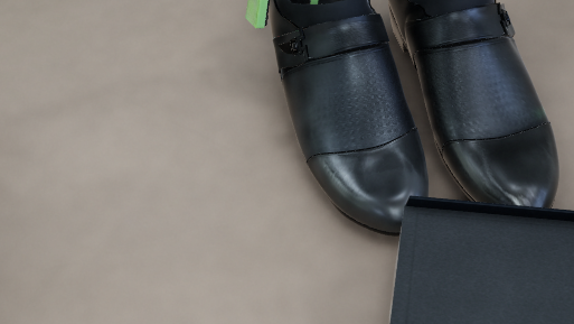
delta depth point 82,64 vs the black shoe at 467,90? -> 13.2 cm behind.
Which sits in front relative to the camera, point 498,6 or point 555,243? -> It's point 555,243.
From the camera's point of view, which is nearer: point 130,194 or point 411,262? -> The nearer one is point 411,262.
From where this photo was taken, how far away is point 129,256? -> Point 129,256 sits about 71.3 cm away.
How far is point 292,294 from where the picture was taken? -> Roughly 68.4 cm from the viewpoint.
